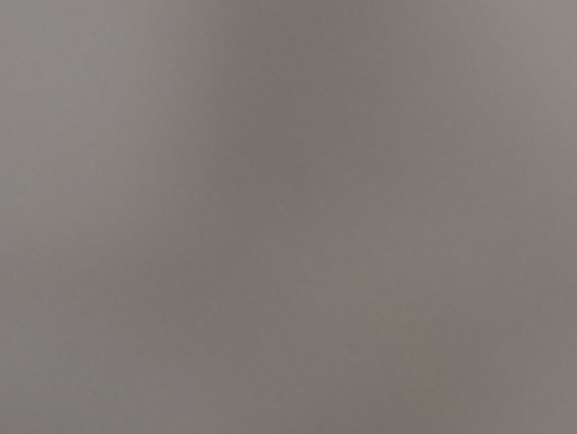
> what is distance of pixel column 300, row 152 to the camera
The distance between the lens and pixel column 300, row 152 is 0.905m.
> For this image, determine the depth of pixel column 474, row 110.
Looking through the camera, pixel column 474, row 110 is about 0.884m away.
> What's the camera's distance to pixel column 73, row 293?
Pixel column 73, row 293 has a depth from the camera of 0.956m.
> Estimate how far from the lens pixel column 82, row 246 is.
Along the camera's viewing axis, pixel column 82, row 246 is 0.944m out.
> What's the z-distance of pixel column 1, row 214 from the camera?
Pixel column 1, row 214 sits 0.943m from the camera.
> Estimate the distance from the camera to pixel column 209, row 234.
The depth of pixel column 209, row 234 is 0.931m.
